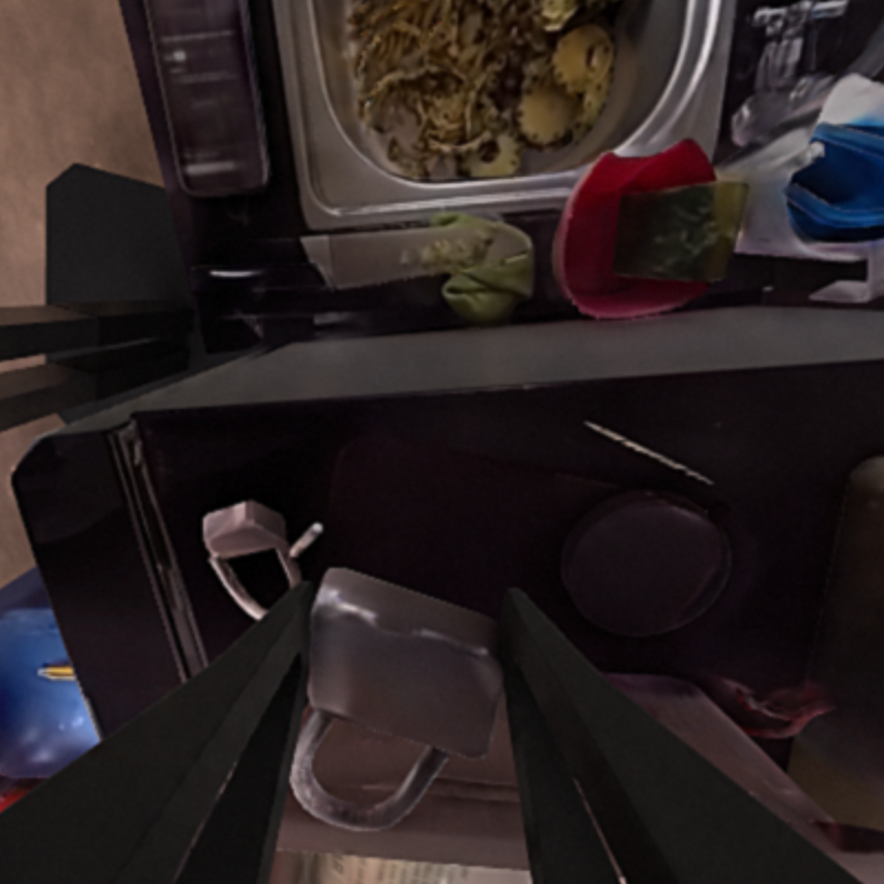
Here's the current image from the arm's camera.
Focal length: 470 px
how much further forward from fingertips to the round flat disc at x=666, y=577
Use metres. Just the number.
0.080
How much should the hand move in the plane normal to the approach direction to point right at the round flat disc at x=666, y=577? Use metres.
0.111 right and 0.062 down
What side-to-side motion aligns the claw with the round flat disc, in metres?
0.111 right
